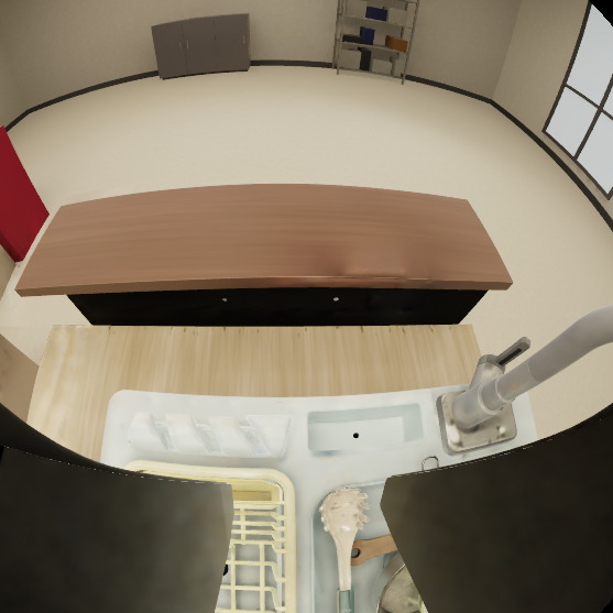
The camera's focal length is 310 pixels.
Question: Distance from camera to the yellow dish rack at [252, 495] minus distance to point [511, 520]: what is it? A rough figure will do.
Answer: Roughly 18 centimetres.

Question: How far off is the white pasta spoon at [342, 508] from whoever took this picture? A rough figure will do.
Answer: Roughly 21 centimetres.

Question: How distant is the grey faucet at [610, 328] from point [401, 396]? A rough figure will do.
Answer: Roughly 17 centimetres.

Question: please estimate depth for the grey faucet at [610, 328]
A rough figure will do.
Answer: Roughly 10 centimetres.

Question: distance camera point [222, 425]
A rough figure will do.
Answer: Roughly 19 centimetres.

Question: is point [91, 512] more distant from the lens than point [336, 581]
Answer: No.

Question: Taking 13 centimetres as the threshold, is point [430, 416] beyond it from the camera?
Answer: Yes.

